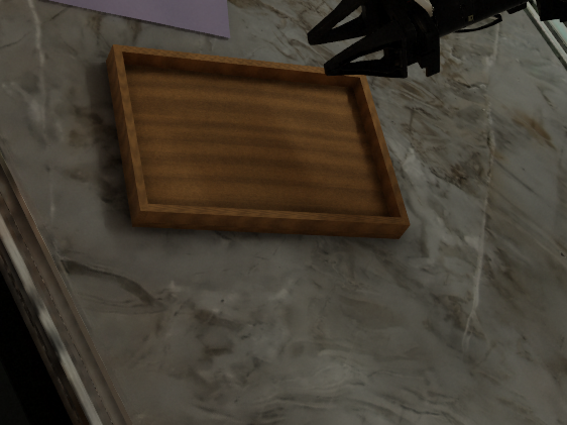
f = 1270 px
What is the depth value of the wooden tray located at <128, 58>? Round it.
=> 121 centimeters
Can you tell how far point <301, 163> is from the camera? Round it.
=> 123 centimeters
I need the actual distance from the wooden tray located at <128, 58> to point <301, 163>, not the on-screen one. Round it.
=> 19 centimeters
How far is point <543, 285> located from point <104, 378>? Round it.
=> 47 centimeters
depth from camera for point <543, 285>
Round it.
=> 127 centimeters
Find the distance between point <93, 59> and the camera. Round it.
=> 122 centimeters
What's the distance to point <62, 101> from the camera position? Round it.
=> 117 centimeters
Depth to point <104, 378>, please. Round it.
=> 104 centimeters
